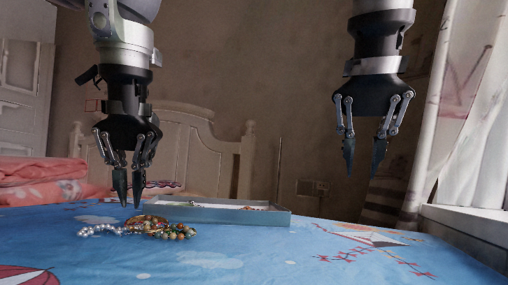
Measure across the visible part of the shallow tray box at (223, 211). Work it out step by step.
Physical size ~ 29.7 cm
Edges: (142, 207), (291, 215)
Apparent size = sqrt((291 - 142)**2 + (215 - 207)**2) = 149 px
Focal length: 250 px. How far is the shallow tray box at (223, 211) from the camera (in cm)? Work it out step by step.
Depth = focal length * physical size / apparent size = 250 * 29.7 / 149 = 49.8 cm
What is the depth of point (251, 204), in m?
0.692
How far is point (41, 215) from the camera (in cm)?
46.6
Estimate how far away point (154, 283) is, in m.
0.234
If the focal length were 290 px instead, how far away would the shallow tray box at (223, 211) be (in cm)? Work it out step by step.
Depth = focal length * physical size / apparent size = 290 * 29.7 / 149 = 57.8 cm
